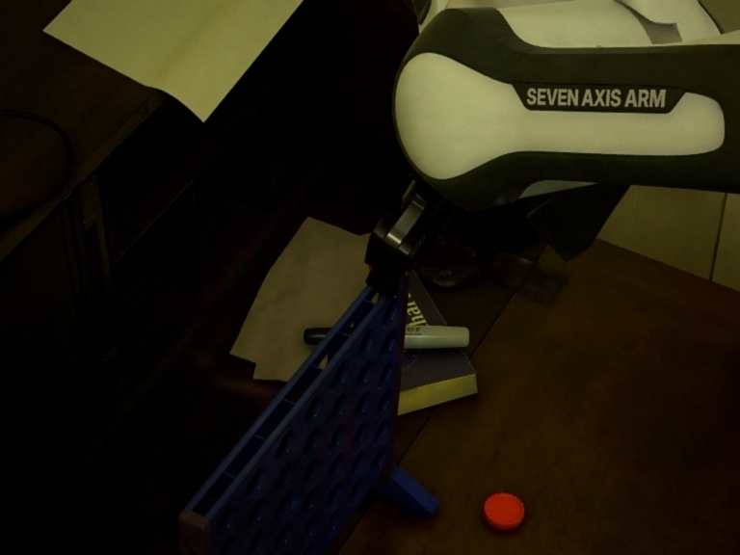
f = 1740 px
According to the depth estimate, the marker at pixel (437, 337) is 4.7 ft from the camera.
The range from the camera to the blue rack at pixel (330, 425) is 3.8 ft.
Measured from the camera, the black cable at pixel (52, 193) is 4.0 ft away.
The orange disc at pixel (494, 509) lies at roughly 4.4 ft from the camera.
